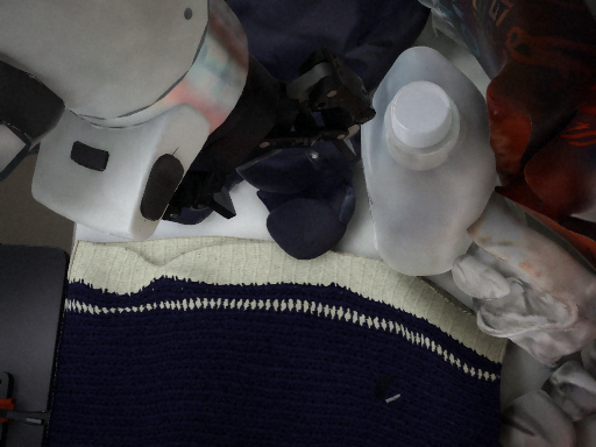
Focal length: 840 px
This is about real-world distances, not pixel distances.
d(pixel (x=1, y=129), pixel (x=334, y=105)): 0.213 m.
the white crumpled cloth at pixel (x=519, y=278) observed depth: 0.753 m.
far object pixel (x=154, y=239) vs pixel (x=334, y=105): Pixel (x=154, y=239).
